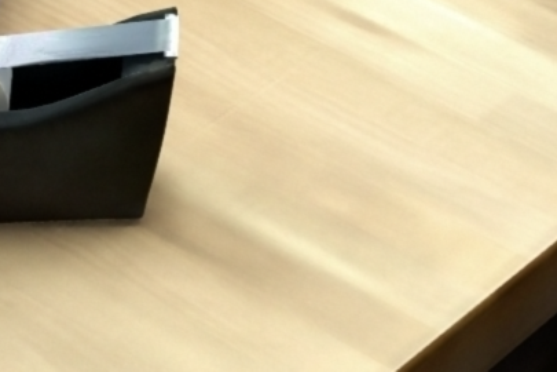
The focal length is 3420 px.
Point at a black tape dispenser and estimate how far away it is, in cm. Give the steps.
Position in the image: (107, 117)
Edge pixels: (28, 33), (35, 221)
Size in the image = √((35 − 28)² + (221 − 33)²) = 188 px
Physical size ≈ 6.7 cm
Distance = focal length × physical size ÷ size in the image = 3420 × 6.7 ÷ 188 = 121.9 cm
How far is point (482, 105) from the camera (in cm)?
128.9
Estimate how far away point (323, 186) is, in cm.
124.3
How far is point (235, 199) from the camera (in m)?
1.23
